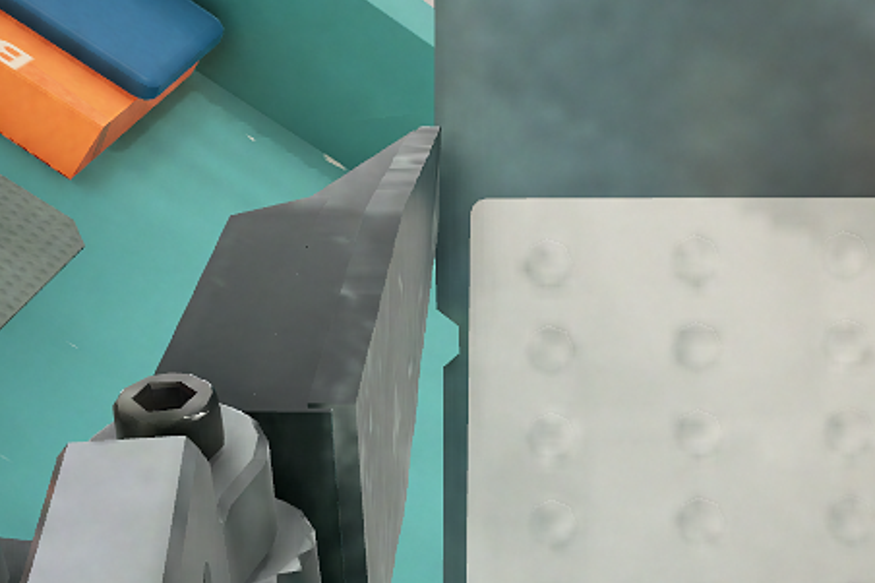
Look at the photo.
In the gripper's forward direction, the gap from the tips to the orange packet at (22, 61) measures 12 in.
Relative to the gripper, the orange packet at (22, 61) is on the left.
